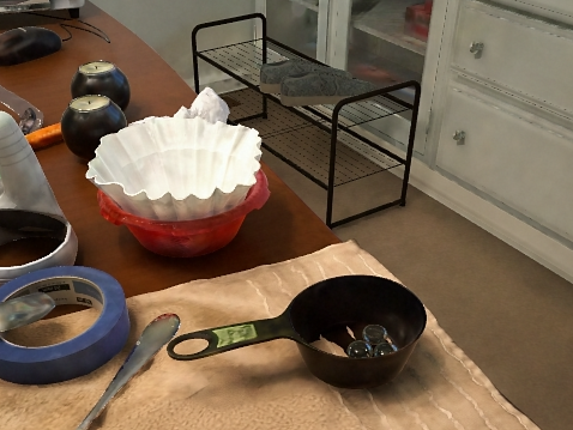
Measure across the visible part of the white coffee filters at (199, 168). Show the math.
Actual size ~ 14.0 cm
Endpoints: (90, 168), (260, 168)
Apparent size = 260 - 90 = 170 px
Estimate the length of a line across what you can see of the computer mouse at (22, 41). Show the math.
Actual size ~ 5.3 cm
Endpoints: (18, 27), (28, 61)
Apparent size = sqrt((28 - 18)**2 + (61 - 27)**2) = 35 px
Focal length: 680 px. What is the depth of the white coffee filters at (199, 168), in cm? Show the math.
Distance from the camera = focal length * actual size / apparent size = 680 * 14.0 / 170 = 56.0 cm
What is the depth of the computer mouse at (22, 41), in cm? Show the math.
Distance from the camera = focal length * actual size / apparent size = 680 * 5.3 / 35 = 103.0 cm
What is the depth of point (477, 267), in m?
1.858
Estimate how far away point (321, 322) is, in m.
0.483
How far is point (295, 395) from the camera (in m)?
0.439
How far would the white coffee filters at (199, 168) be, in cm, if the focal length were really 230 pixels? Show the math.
Distance from the camera = focal length * actual size / apparent size = 230 * 14.0 / 170 = 18.9 cm
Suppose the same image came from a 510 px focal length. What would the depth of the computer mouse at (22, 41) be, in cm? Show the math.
Distance from the camera = focal length * actual size / apparent size = 510 * 5.3 / 35 = 77.2 cm
